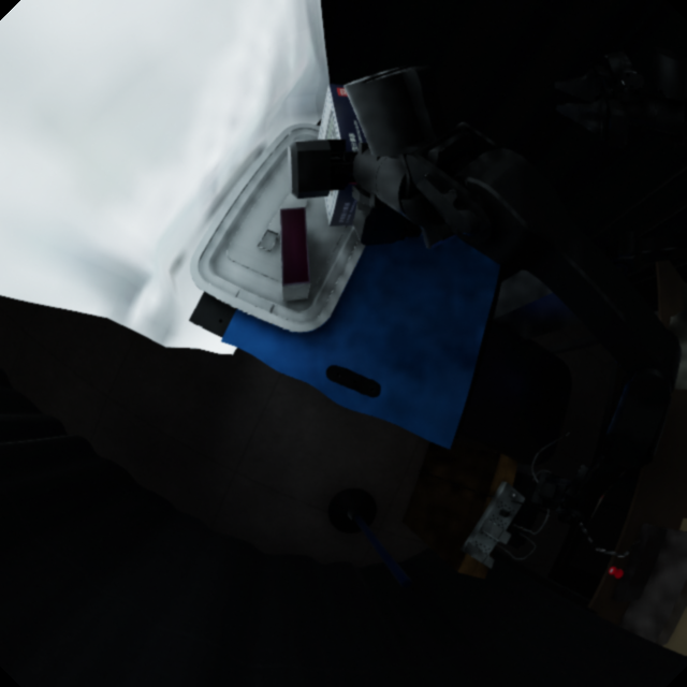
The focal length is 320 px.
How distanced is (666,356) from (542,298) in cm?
60.7

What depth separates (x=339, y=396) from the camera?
1.498ft

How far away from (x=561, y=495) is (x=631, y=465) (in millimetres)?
286

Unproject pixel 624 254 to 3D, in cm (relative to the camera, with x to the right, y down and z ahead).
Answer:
(56.4, -17.8, 46.3)

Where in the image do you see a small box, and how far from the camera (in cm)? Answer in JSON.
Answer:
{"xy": [300, 256], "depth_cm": 41.5}

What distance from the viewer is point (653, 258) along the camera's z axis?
42.7 centimetres

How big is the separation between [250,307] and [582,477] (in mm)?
561

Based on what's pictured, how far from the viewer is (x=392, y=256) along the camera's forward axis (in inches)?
20.19

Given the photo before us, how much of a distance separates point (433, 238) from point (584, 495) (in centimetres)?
42.5

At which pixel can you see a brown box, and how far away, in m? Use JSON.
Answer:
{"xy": [437, 525], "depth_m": 0.913}

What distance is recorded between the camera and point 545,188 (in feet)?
0.581

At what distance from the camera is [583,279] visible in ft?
0.548

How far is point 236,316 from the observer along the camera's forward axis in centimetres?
45.3

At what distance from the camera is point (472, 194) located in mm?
176

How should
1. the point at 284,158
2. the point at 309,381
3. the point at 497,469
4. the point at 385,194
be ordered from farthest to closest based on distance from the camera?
1. the point at 497,469
2. the point at 284,158
3. the point at 309,381
4. the point at 385,194

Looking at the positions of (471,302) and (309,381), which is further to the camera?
(471,302)

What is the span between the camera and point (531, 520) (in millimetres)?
762

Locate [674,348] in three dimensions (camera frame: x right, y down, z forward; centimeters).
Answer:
(24.5, 0.4, 15.1)

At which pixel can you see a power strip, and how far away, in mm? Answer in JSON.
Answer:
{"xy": [502, 507], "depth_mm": 729}

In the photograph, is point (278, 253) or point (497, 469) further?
point (497, 469)
